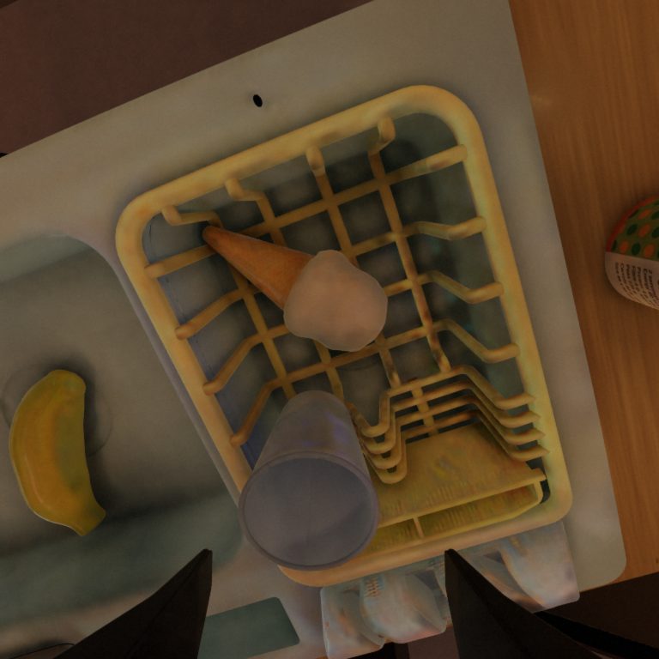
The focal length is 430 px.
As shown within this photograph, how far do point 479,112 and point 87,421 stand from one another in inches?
9.94

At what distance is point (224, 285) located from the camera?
0.216m

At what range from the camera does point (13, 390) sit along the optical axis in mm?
243

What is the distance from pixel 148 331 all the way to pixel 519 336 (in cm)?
14.3

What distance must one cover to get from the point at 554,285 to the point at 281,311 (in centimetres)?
12.5

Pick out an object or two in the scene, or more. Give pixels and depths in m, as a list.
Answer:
- yellow dish rack [421,477]: 0.199 m
- toy ice cream cone [311,287]: 0.172 m
- yellow toy banana [45,405]: 0.220 m

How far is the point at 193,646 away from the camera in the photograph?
11.4 cm

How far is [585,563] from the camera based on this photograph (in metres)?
0.200

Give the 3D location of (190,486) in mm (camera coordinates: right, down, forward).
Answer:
(-84, 95, 259)

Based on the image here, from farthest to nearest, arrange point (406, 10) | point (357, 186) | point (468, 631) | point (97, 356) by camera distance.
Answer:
point (97, 356)
point (357, 186)
point (406, 10)
point (468, 631)

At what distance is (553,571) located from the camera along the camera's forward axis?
17.9cm

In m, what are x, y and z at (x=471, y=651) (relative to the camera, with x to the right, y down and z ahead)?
(0.036, 0.082, 0.108)

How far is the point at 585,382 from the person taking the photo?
17.4 centimetres

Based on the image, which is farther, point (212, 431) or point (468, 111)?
point (212, 431)

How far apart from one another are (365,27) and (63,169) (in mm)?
115

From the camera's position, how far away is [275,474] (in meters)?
0.189

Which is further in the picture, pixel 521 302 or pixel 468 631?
pixel 521 302

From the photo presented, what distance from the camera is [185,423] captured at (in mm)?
246
